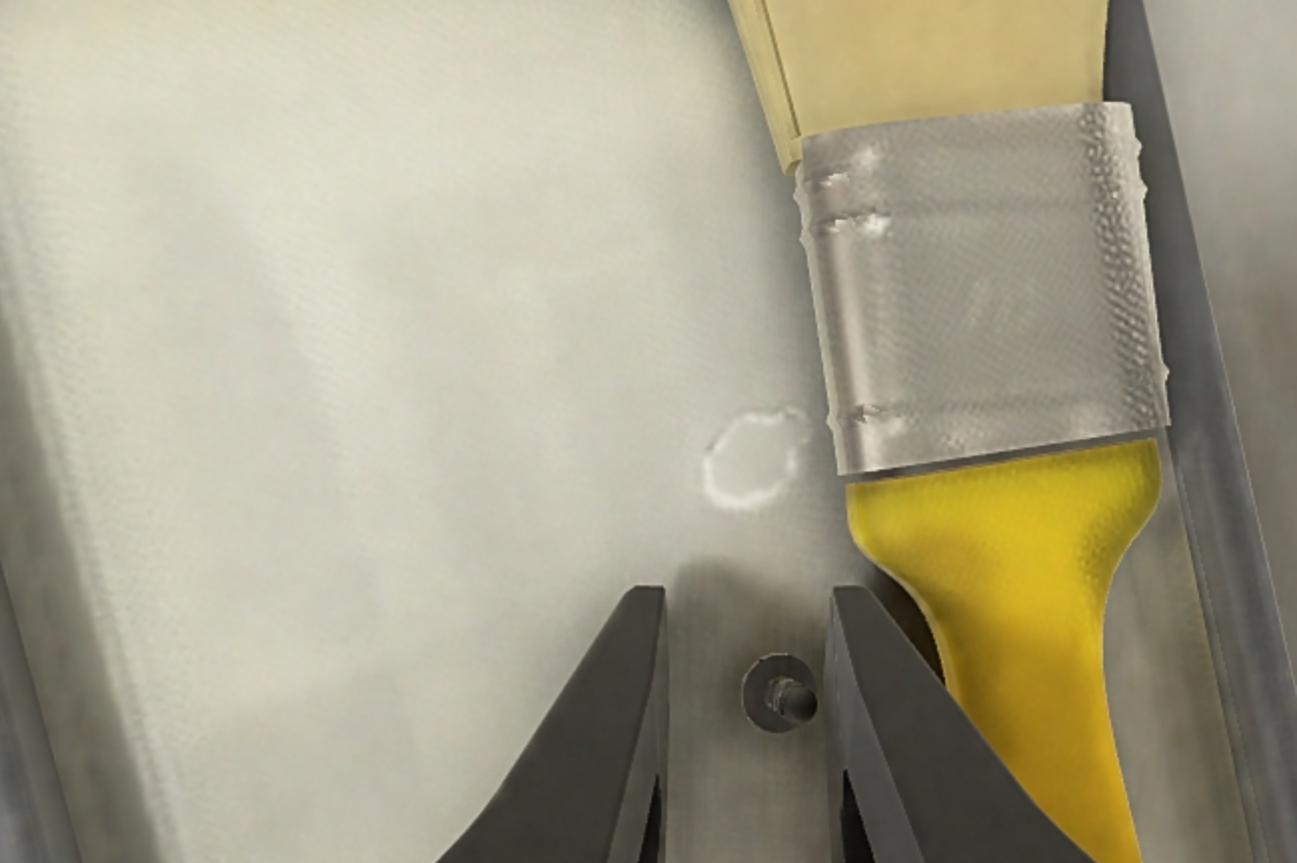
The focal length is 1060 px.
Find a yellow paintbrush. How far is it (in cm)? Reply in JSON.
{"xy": [952, 274], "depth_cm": 9.6}
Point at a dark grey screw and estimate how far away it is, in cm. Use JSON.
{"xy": [788, 678], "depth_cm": 10.0}
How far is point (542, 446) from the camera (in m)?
0.098
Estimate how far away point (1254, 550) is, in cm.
11.5
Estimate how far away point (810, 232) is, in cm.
9.7
